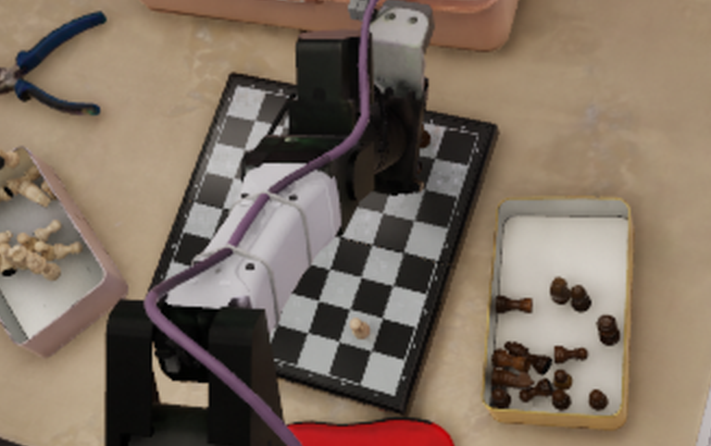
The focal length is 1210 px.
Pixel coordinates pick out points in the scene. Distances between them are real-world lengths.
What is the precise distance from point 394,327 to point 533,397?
5.38 inches

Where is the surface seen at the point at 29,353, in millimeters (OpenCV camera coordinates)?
(-327, 131, 1200)

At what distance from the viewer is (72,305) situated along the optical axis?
1.147 meters

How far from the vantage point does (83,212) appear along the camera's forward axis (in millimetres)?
1240

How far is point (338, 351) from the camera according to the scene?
110.1 centimetres

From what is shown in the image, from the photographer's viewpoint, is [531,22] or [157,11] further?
[157,11]

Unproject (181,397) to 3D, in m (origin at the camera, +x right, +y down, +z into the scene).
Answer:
(-0.165, 0.165, 1.143)

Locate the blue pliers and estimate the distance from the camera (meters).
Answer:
(3, 85), 1.307 meters

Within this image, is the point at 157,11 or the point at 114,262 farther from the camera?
the point at 157,11

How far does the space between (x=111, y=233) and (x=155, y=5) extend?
24.9 cm

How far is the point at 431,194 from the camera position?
113.0 centimetres

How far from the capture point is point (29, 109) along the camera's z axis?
1302mm

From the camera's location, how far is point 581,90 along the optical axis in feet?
3.763

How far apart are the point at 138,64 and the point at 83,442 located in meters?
0.404

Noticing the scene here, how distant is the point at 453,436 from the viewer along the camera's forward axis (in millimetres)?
1066

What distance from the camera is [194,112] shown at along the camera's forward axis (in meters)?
1.247

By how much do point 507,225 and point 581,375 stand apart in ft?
0.503

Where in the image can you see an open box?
(25, 316)
